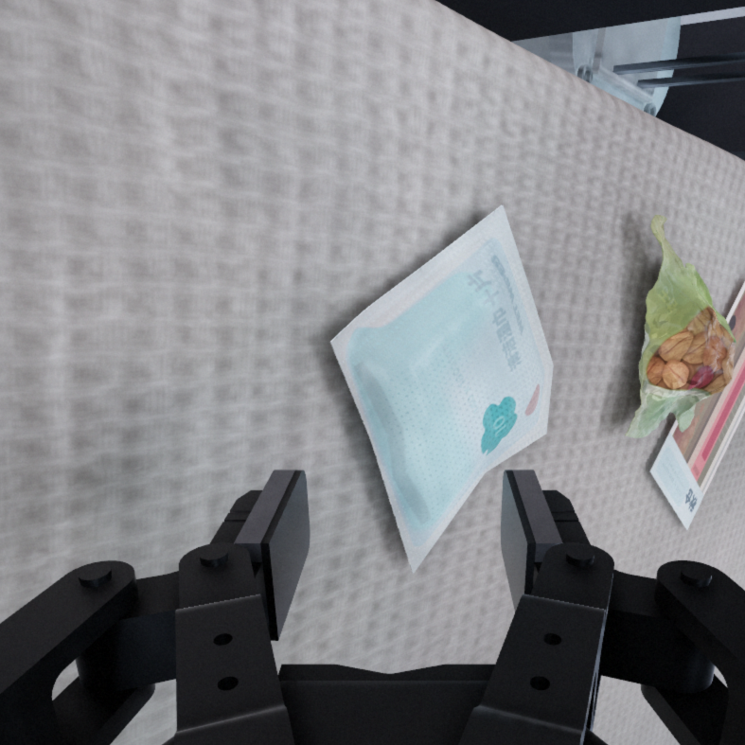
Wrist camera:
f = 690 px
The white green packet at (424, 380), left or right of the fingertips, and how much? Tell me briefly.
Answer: Estimate: 4 millimetres to the right.
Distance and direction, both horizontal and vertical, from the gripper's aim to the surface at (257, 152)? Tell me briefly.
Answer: Roughly 38 millimetres to the left and 79 millimetres up.
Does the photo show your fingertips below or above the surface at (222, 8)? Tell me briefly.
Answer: In the photo, the fingertips are below the surface at (222, 8).
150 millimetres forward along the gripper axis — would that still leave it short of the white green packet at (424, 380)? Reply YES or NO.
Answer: NO
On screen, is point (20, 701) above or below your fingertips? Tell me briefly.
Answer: Point (20, 701) appears below the fingertips in the image.
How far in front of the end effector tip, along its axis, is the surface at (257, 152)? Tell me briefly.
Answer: 46 millimetres in the pointing direction.
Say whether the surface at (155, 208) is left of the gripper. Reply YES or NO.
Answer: YES
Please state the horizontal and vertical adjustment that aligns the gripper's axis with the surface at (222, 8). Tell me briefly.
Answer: Move 42 millimetres to the left and 110 millimetres up to align with the surface at (222, 8).
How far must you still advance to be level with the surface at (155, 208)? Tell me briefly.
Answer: The surface at (155, 208): 26 millimetres.
